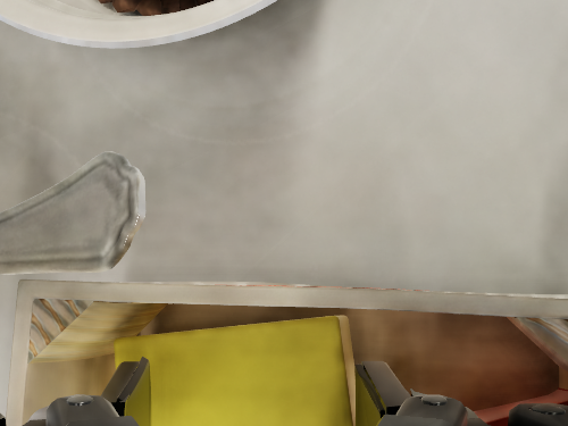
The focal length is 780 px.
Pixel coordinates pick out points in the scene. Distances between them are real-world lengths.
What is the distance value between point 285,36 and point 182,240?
71 millimetres

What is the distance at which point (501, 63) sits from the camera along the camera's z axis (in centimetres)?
22.9

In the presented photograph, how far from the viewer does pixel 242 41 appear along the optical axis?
24.6 centimetres

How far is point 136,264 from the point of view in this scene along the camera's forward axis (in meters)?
0.242

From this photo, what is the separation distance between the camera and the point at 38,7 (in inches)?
7.84

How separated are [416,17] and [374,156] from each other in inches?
1.74

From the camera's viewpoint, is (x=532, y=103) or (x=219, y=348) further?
(x=532, y=103)

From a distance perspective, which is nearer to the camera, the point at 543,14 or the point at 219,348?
the point at 219,348

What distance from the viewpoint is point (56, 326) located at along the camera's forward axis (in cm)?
17.8

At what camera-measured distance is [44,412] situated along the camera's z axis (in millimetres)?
153

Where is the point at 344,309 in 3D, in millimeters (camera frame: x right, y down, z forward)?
(17, 27, 223)

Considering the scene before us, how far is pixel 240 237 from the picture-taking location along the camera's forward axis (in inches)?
9.32

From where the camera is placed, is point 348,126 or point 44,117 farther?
point 44,117

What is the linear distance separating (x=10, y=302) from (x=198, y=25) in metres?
0.117

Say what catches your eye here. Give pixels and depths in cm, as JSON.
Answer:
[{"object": "metal spoon", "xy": [33, 242], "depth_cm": 16.2}]

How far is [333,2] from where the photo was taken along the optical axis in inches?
9.51

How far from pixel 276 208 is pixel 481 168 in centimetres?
6.0

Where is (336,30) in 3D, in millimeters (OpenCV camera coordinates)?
(16, -56, 240)
